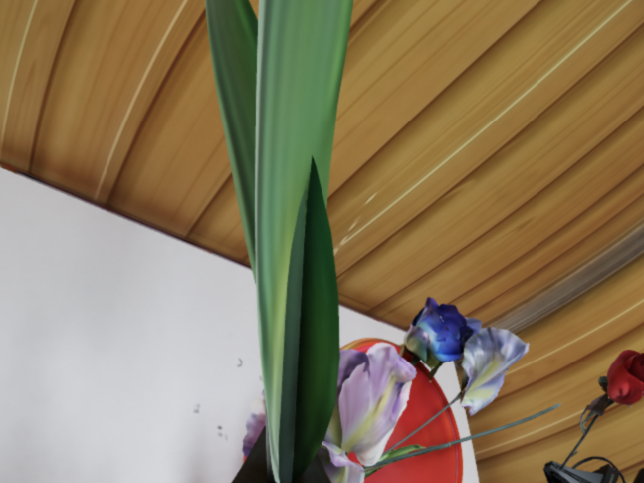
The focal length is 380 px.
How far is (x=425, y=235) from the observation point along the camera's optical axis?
0.527 m

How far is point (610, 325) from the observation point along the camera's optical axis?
57.3 centimetres

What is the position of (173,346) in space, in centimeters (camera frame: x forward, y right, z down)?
(37.0, -15.8, 11.0)

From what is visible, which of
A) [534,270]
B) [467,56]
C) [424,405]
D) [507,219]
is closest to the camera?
[467,56]

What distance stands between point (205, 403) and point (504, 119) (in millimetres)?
457

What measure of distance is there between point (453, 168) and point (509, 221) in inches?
6.06

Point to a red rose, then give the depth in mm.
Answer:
[632, 374], 239 mm

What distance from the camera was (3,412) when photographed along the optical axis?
210 mm

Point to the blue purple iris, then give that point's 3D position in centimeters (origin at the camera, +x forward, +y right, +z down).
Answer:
[483,351], at (32.6, 15.5, 10.0)

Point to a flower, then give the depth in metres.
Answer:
(400,455), 0.325 metres

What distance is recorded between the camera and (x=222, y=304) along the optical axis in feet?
1.472

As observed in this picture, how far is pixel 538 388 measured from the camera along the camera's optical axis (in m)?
0.641

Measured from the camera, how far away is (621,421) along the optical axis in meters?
0.476

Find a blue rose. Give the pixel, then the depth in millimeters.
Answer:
(440, 325), 334 millimeters

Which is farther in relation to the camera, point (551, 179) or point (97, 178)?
point (551, 179)

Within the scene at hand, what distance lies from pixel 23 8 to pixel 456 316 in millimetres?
516

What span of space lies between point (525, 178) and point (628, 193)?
0.248 metres

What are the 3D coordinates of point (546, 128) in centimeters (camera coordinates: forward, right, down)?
(40.1, 28.1, -14.4)

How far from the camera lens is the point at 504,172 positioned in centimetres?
45.0

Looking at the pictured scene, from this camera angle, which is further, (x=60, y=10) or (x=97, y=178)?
(x=97, y=178)

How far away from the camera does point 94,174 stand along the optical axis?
389mm
